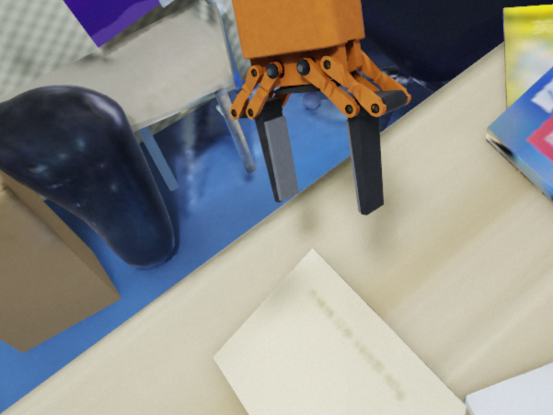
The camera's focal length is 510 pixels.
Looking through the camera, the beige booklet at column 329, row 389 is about 40 cm away.
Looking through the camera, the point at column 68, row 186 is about 110 cm away.
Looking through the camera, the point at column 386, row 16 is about 112 cm away.
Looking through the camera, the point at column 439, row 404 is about 38 cm away.
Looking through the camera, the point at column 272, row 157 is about 38 cm away.
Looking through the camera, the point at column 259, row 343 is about 44 cm away.
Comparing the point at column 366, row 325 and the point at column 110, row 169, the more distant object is the point at column 110, row 169.
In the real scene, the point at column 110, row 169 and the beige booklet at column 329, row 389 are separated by 85 cm, point to point.
